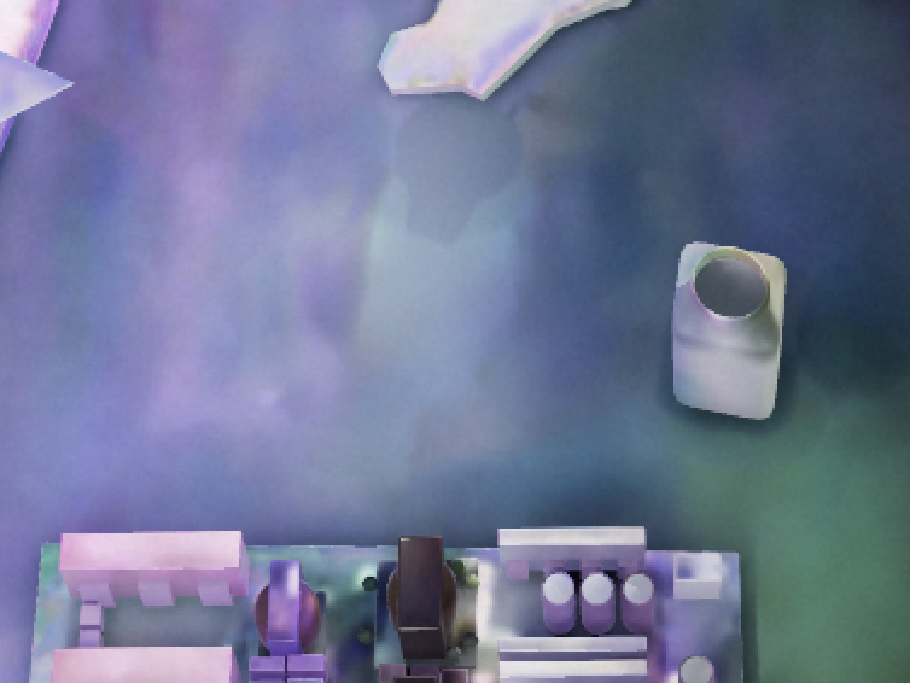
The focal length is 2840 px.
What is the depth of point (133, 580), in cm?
136.9
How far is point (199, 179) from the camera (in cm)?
151.9
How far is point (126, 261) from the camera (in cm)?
149.8
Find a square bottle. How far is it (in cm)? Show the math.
Position in the image: (713, 363)
Edges: (673, 325), (782, 336)
Size in the image = sqrt((782 - 673)**2 + (336 - 325)**2) = 110 px
True size ~ 5.3 cm
Depth = focal length * true size / size in the image = 2840 * 5.3 / 110 = 136.8 cm
